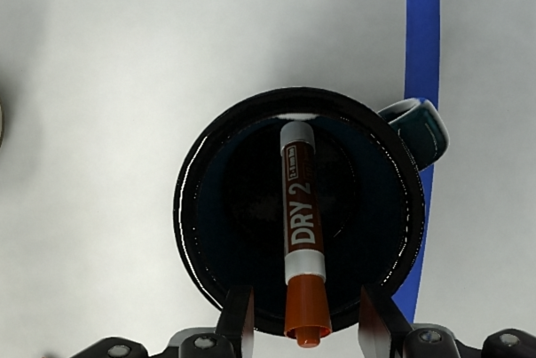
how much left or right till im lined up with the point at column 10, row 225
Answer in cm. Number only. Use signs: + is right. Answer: -20.4
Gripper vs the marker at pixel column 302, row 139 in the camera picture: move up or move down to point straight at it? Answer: up
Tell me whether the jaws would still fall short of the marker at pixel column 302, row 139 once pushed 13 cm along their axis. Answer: no
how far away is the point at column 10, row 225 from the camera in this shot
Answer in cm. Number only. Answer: 25.0
